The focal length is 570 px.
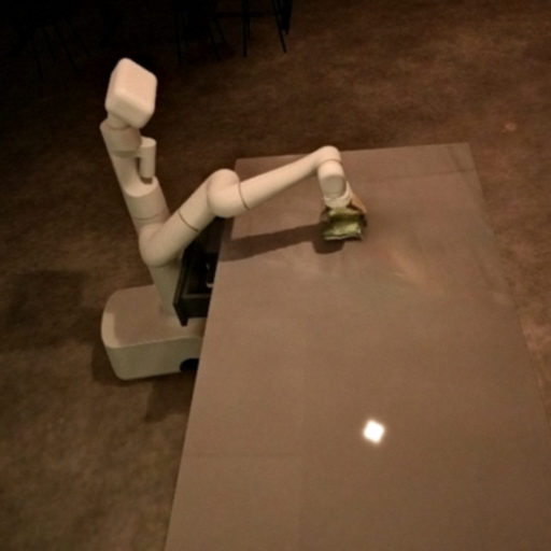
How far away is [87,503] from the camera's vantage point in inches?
90.88

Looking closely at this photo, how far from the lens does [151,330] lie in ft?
8.260

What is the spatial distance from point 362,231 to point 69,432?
5.267ft

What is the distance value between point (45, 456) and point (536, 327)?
225.3 cm

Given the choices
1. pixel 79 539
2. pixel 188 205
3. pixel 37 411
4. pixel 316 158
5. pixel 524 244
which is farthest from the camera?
pixel 524 244

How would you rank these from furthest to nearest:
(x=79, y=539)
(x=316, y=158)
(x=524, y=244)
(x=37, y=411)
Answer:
1. (x=524, y=244)
2. (x=37, y=411)
3. (x=79, y=539)
4. (x=316, y=158)

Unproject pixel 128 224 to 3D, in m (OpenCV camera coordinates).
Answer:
(-0.895, -0.311, 3.474)

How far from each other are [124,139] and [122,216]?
171.9cm

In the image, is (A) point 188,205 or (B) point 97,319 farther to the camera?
(B) point 97,319

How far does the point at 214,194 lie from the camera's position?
1777mm

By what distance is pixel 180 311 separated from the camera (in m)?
2.045

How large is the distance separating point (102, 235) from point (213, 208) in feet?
6.086

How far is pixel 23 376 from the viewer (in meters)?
2.791

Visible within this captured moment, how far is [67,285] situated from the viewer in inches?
125.24

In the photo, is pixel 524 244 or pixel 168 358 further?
pixel 524 244

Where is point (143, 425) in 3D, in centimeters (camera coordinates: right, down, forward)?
(-58.2, 66.2, 251.6)

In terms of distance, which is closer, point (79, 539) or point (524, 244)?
point (79, 539)

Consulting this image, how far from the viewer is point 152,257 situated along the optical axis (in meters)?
2.061

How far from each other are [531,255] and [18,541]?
2.649 metres

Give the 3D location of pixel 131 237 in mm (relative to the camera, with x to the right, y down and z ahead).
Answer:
(-854, -227, 3388)

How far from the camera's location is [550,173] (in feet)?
10.756

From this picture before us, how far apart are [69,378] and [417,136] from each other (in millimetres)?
2548

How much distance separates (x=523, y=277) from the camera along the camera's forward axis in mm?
2796
